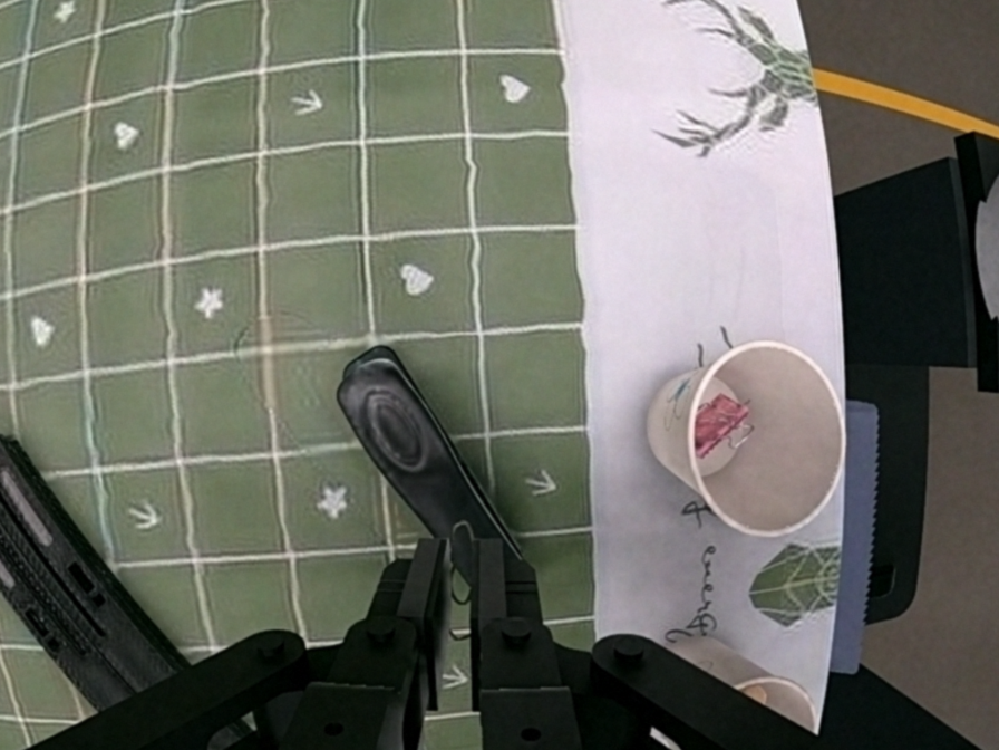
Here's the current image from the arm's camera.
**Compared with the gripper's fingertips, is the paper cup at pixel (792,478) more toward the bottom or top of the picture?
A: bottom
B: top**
B: top

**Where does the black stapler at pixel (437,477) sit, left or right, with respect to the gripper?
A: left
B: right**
A: left

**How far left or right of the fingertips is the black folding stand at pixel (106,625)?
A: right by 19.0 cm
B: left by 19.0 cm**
B: left by 19.0 cm

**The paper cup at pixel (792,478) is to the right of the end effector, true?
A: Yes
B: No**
A: Yes

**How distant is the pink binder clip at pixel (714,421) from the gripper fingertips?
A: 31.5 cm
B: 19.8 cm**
B: 19.8 cm

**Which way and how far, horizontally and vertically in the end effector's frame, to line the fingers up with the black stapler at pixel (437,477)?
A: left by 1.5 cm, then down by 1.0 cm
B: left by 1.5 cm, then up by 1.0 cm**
A: left by 1.5 cm, then down by 1.0 cm

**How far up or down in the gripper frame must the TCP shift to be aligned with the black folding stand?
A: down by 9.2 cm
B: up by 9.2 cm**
A: down by 9.2 cm

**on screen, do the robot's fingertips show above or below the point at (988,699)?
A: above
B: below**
A: above

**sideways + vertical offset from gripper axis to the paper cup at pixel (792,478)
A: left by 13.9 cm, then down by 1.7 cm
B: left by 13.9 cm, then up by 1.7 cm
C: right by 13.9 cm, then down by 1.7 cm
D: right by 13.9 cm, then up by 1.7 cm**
C: right by 13.9 cm, then down by 1.7 cm

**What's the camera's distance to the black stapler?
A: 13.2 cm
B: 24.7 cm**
B: 24.7 cm

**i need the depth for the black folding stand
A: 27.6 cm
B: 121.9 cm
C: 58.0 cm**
A: 27.6 cm

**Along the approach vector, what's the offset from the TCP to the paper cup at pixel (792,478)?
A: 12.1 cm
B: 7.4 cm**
A: 12.1 cm

